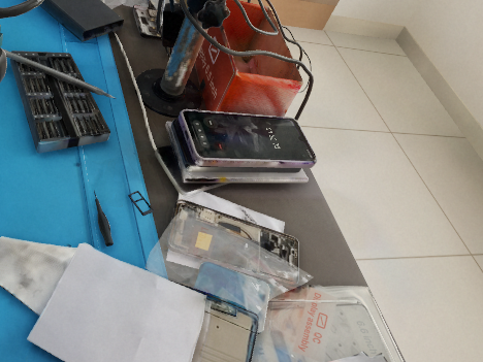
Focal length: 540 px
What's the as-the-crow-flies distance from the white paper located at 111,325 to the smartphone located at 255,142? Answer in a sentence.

The Euclidean distance from the white paper located at 111,325 to the smartphone located at 255,142 measures 11.2 inches.

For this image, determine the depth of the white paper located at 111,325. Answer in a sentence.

Relative to the camera, the white paper located at 111,325 sits at a depth of 18.1 inches.

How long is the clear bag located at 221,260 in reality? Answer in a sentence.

Physically, the clear bag located at 221,260 is about 5.0 inches in length.

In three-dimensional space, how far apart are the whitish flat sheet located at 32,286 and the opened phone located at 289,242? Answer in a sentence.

Going straight from the whitish flat sheet located at 32,286 to the opened phone located at 289,242 covers 11.1 inches.

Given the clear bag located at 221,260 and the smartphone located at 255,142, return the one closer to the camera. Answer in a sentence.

Comparing the clear bag located at 221,260 and the smartphone located at 255,142, the smaller distance from the camera belongs to the clear bag.

